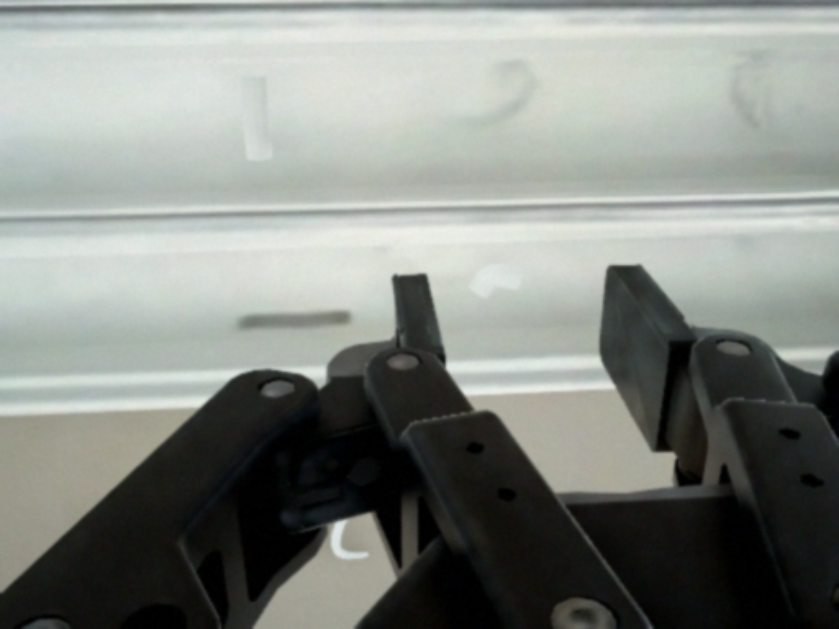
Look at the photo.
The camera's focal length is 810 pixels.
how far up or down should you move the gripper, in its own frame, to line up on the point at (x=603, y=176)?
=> 0.6 inches up
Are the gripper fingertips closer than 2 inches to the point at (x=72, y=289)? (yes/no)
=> no
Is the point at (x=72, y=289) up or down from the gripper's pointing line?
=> down
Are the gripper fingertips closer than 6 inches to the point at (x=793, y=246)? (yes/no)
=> yes
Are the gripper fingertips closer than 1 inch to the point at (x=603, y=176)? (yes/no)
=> no
